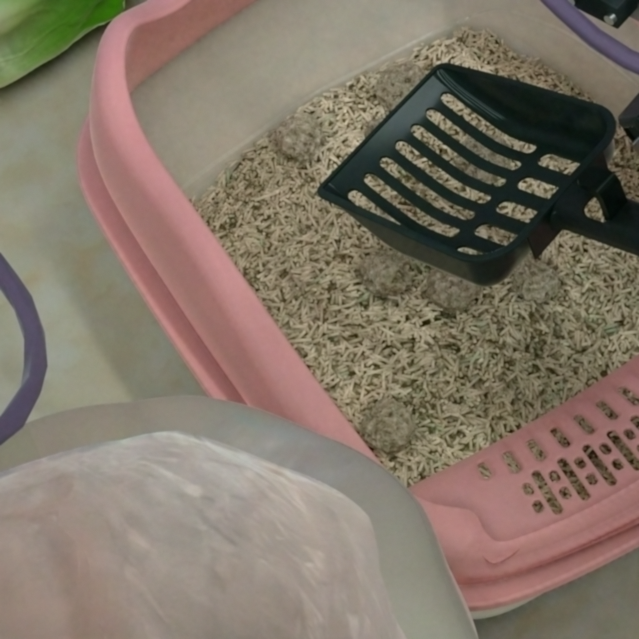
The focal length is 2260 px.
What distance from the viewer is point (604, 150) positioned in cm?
99.4

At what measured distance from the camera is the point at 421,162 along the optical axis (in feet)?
3.803

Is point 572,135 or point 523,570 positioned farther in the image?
point 572,135

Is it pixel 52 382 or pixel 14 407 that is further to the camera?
pixel 52 382

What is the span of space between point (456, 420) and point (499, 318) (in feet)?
0.195

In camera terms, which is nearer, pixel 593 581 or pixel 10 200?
pixel 593 581

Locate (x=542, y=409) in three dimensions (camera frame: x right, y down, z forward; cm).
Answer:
(10.7, 4.3, 108.3)

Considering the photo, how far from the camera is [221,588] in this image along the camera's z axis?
0.864 m

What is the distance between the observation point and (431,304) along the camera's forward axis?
1.110 m

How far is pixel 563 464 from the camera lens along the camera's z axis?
1.070 meters

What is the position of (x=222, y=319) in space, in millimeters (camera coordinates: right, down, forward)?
(-43, 0, 1002)

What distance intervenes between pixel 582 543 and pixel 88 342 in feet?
1.040

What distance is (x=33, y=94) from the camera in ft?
4.123

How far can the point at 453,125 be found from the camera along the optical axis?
117.5cm

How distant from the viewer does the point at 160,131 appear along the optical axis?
116.2 centimetres

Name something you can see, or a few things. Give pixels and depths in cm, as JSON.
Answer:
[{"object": "black litter scoop", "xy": [483, 91], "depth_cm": 105.6}]

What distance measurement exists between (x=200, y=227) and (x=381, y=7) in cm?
23.9

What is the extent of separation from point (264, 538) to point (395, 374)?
0.273 meters
